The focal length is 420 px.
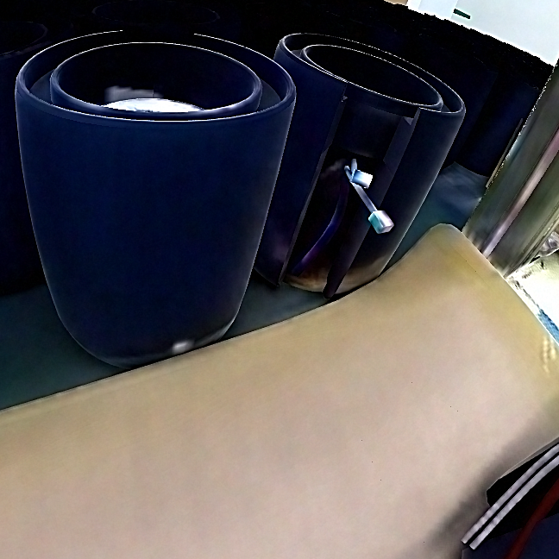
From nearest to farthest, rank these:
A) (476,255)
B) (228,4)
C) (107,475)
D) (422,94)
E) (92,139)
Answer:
1. (92,139)
2. (107,475)
3. (422,94)
4. (228,4)
5. (476,255)

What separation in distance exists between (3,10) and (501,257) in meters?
0.39

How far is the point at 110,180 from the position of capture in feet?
0.31

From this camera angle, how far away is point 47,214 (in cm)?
10.7

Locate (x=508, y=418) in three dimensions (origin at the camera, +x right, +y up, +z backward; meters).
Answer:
(0.109, -0.065, -0.169)

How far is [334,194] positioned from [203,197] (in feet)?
0.31

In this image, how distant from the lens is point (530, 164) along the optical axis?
0.703 ft

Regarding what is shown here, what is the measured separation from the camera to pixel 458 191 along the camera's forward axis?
1.171ft

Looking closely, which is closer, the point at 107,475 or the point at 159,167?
the point at 159,167

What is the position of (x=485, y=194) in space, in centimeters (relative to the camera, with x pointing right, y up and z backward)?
(13.5, 5.6, -24.8)

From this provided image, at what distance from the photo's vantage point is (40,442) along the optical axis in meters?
0.12

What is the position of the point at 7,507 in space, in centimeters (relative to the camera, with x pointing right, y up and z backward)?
(-8.6, -7.2, -9.8)

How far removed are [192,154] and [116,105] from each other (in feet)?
0.23

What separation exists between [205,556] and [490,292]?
0.682 ft

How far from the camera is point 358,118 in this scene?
152 millimetres

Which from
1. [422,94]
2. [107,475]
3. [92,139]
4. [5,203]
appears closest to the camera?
[92,139]

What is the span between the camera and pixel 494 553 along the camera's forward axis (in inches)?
3.93

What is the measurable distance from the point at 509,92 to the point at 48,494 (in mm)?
441

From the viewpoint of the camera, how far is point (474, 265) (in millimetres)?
244

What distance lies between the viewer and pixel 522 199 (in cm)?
23.2

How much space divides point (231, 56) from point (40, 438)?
0.16 m

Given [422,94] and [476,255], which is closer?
[422,94]

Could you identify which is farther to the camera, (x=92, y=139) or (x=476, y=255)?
(x=476, y=255)
